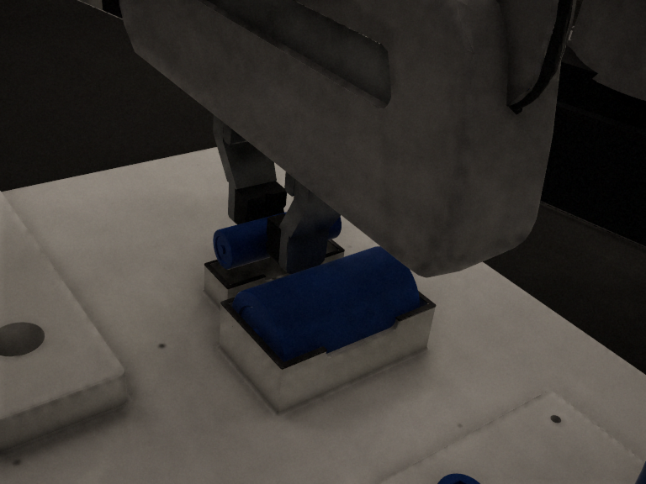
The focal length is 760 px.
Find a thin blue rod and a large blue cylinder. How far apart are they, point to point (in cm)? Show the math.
Thin blue rod: at (237, 241), depth ≈ 27.4 cm
Large blue cylinder: at (372, 281), depth ≈ 25.7 cm
Gap across the image ≈ 5.0 cm
Depth gap = 27.4 - 25.7 = 1.7 cm
Straight-line distance = sqrt(gap across the image^2 + depth gap^2) = sqrt(5.0^2 + 1.7^2) = 5.3 cm
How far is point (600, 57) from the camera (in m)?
0.52
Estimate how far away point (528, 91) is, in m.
0.17
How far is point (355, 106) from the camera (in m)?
0.20
